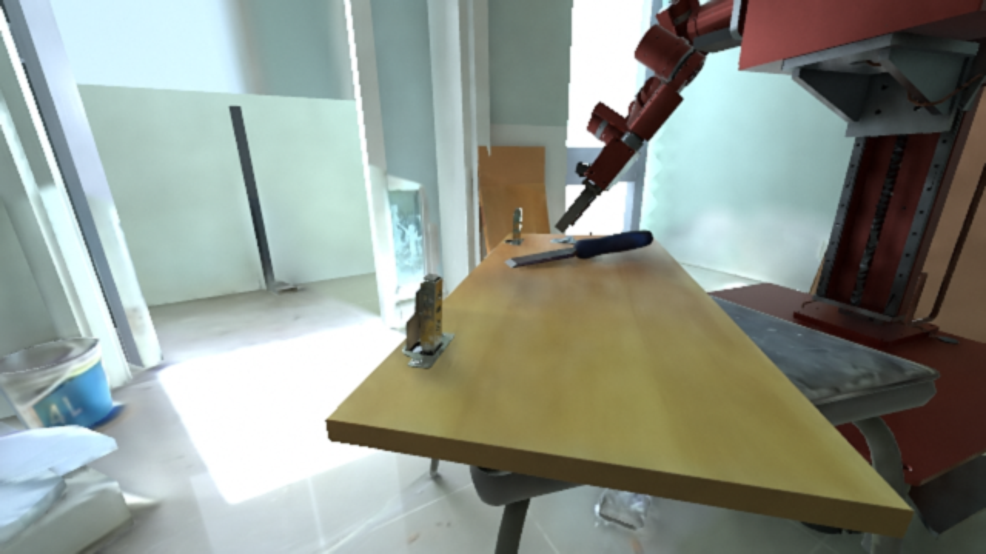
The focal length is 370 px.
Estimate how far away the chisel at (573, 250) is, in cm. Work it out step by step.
Physical span ≈ 24.5 cm
Edge pixels: (506, 264), (653, 235)
Span in pixels = √((653 − 506)² + (264 − 235)²) = 150 px
Distance from the camera = focal length × physical span / span in pixels = 370 × 24.5 / 150 = 60.4 cm
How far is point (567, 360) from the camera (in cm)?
29.1
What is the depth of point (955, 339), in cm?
73.9
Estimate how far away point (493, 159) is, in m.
1.252
